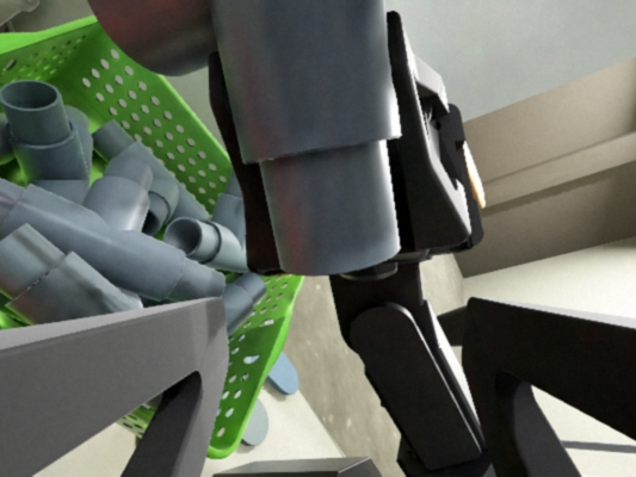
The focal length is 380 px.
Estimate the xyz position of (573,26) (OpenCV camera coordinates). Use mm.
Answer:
(200, -165, 290)

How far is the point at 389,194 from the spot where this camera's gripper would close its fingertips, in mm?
33

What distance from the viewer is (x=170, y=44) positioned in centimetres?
9.5

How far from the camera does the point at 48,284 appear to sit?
18.8cm

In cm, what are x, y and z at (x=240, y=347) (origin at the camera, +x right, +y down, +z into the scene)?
(-7.4, 10.4, 36.8)

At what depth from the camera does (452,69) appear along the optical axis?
12.99 inches

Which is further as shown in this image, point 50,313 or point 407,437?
point 407,437

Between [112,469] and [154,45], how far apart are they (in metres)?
0.561

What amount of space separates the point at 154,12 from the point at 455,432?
29.6 cm

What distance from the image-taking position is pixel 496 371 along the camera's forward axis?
57 mm

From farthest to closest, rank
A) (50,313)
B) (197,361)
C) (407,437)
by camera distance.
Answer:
1. (407,437)
2. (50,313)
3. (197,361)

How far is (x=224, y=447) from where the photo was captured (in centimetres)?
27.8

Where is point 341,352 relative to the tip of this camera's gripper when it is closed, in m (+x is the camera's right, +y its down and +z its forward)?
(0.083, 0.395, 1.308)

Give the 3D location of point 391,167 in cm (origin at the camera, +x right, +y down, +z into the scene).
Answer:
(3.4, -3.3, 17.3)

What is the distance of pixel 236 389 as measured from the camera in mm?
325

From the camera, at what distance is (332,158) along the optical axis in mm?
77

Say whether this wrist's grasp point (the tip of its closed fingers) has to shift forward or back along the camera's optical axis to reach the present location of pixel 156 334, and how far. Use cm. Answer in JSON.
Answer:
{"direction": "back", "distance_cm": 2.7}

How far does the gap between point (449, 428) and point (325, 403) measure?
101.3cm

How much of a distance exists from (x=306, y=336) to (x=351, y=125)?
119.9 centimetres

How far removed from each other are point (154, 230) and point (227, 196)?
6.6cm

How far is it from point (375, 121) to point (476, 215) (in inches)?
3.77

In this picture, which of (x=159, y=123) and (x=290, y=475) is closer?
(x=159, y=123)

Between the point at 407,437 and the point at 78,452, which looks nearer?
the point at 407,437

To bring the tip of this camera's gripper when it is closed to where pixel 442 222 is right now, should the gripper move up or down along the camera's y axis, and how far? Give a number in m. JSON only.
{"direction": "up", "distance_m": 0.023}

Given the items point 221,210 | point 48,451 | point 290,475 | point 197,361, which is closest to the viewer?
point 48,451

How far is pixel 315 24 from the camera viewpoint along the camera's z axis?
0.069 metres

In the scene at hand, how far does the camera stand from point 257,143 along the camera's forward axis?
7.8 centimetres
